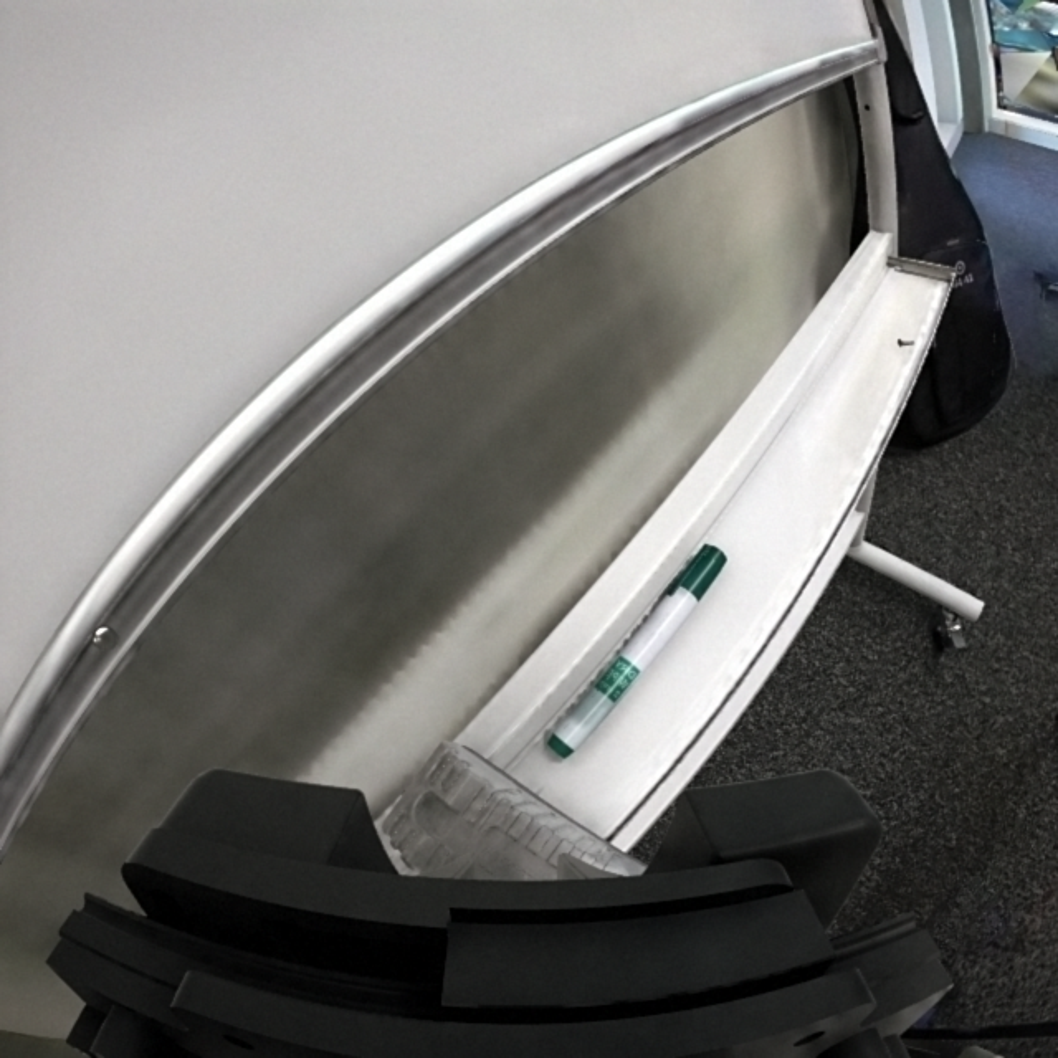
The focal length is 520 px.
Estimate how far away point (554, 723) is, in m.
0.28
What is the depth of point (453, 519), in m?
0.57
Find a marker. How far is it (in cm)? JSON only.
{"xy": [627, 665], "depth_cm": 26.4}
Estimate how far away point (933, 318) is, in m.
0.33
